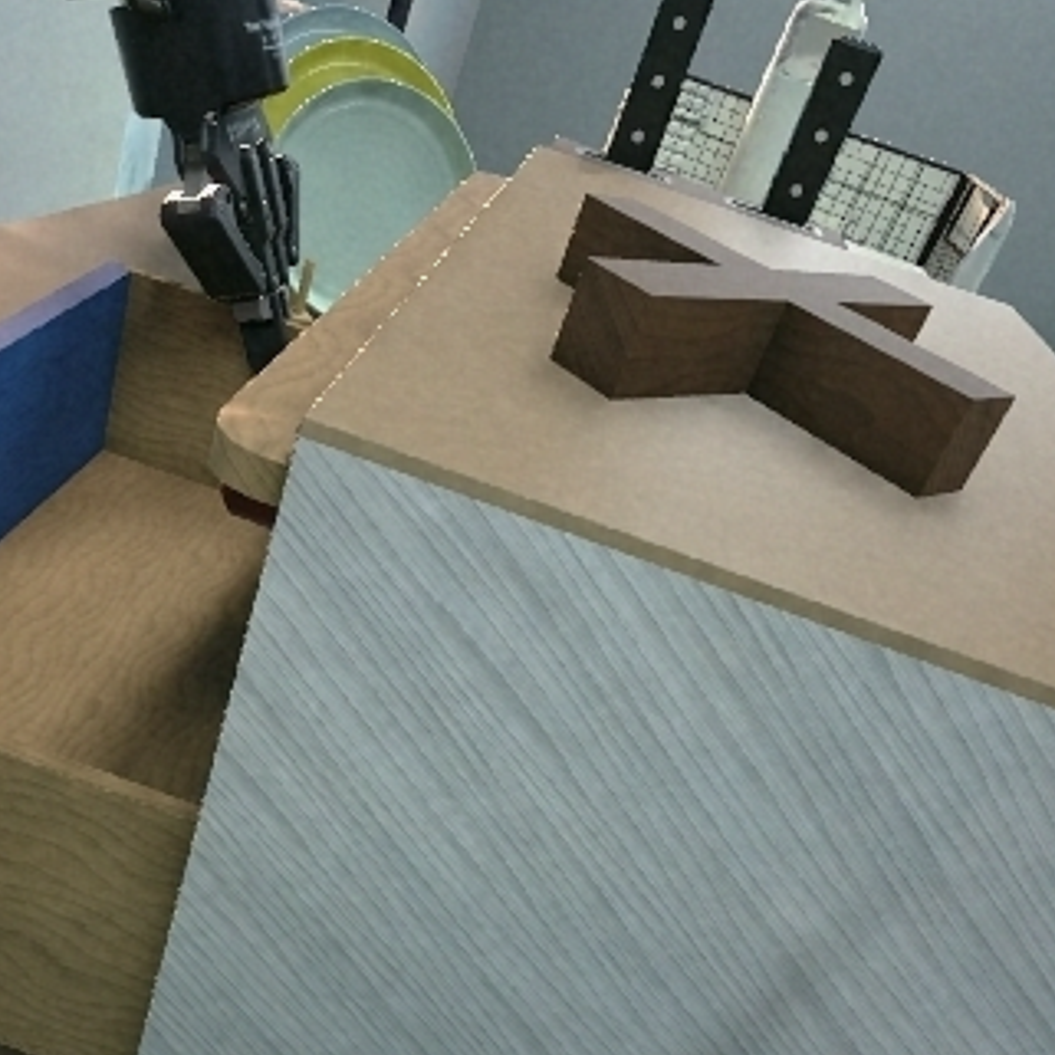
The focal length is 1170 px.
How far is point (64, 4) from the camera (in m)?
1.957
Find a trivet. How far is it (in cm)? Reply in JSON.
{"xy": [892, 419], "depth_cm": 27.5}
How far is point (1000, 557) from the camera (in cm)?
25.6
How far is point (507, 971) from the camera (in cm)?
26.8
